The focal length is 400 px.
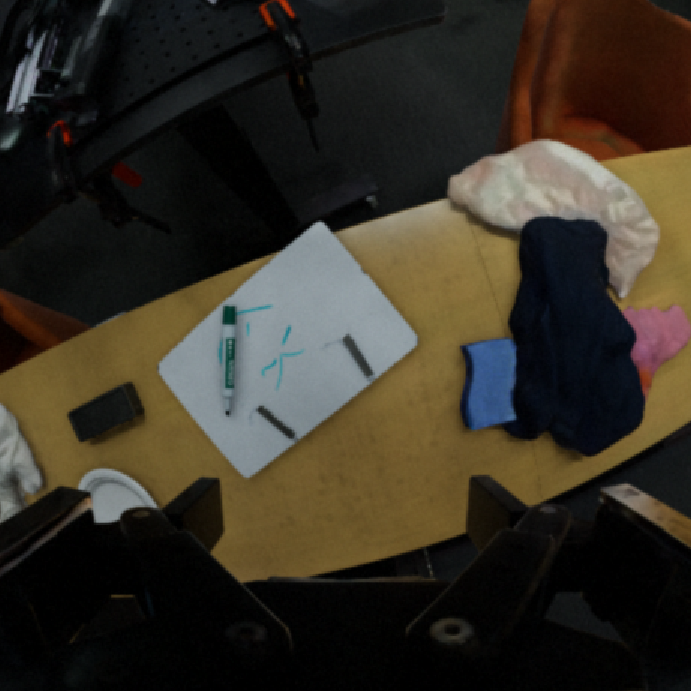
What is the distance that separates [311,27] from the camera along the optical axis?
31.4 cm

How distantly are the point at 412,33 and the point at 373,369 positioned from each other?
1.39 metres

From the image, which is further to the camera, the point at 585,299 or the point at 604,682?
the point at 585,299

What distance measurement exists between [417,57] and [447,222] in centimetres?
112.8

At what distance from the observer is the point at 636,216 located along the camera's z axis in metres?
0.43

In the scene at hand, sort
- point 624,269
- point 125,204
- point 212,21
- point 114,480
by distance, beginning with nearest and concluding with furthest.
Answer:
point 212,21, point 125,204, point 624,269, point 114,480

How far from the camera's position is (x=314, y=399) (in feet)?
1.64

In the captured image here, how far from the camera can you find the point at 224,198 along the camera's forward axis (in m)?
1.22

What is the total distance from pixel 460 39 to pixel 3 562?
1712 mm

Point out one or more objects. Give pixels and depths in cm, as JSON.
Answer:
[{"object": "pale crumpled cloth", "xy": [631, 248], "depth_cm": 43.4}, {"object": "green marker", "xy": [228, 339], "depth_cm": 47.9}, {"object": "whiteboard", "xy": [321, 317], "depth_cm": 49.1}, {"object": "dark navy cloth", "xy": [559, 388], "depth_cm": 43.9}, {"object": "blue sponge", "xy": [493, 408], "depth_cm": 47.8}]

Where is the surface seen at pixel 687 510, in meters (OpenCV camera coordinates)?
(0.482, 0.236, 0.378)

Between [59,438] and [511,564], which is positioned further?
[59,438]

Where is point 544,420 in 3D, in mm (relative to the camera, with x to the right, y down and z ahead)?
(250, 95, 450)

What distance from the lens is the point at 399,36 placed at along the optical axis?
3.803 ft

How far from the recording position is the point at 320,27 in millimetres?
313

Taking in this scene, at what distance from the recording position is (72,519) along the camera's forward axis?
71mm

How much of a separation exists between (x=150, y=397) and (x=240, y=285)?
0.21 meters

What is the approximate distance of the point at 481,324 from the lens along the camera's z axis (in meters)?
0.49
